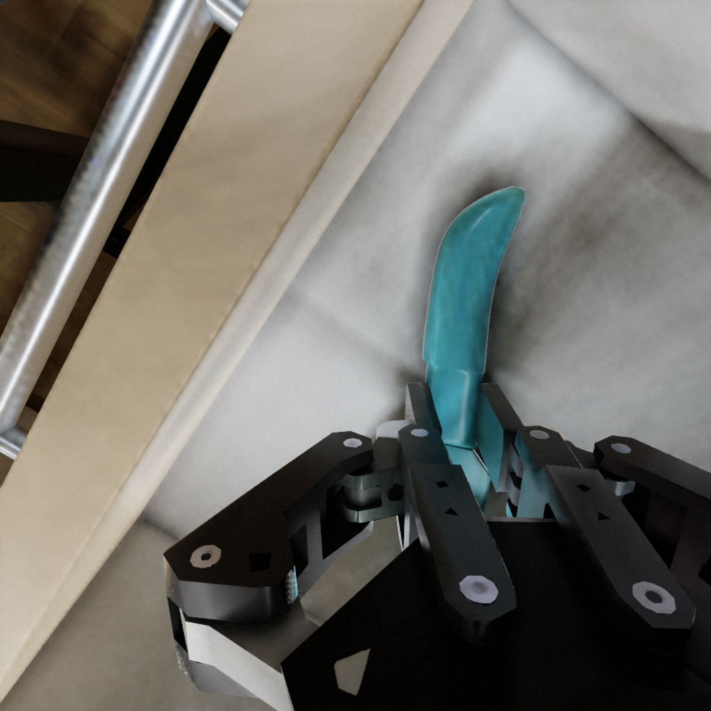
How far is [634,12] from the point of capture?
0.109 meters

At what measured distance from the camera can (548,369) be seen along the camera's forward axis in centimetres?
17.7

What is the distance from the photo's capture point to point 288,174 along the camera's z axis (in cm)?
6.2

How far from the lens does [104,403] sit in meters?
0.074

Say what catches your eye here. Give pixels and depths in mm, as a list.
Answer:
- teal knife (475, 281): 148 mm

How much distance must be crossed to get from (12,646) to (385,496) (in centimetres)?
8.5

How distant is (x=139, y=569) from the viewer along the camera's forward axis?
0.187 meters

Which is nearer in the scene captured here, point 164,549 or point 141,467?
point 141,467

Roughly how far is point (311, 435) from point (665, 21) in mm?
166

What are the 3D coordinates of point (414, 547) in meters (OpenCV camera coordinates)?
(0.012, 0.037, 0.088)

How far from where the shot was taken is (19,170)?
0.498m

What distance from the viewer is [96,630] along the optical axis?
0.521 feet

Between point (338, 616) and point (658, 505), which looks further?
point (658, 505)

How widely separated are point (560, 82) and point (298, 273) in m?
0.107

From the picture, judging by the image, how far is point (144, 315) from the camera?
6.9 cm

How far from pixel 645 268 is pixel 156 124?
6.42 inches

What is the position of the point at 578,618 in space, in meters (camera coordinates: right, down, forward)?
(0.035, 0.041, 0.071)
